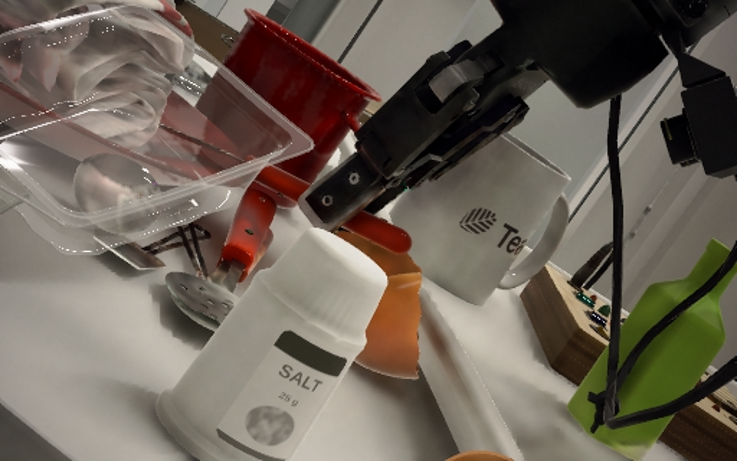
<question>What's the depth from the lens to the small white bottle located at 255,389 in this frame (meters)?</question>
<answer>0.424 metres</answer>
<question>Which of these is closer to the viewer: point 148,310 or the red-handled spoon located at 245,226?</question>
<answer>point 148,310</answer>
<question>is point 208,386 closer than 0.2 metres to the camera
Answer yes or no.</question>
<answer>no</answer>
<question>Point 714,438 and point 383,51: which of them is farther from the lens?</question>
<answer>point 383,51</answer>
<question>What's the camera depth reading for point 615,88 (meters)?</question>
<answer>0.655 metres</answer>
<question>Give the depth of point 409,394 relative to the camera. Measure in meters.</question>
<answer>0.645 metres</answer>
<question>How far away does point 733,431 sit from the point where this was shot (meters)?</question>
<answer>0.885 metres</answer>
